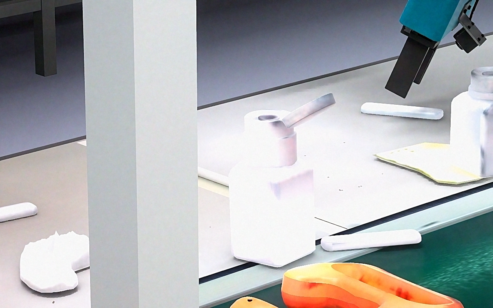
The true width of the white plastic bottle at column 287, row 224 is 0.07 m.
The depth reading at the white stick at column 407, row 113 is 2.04 m.
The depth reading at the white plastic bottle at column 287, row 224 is 1.62 m.
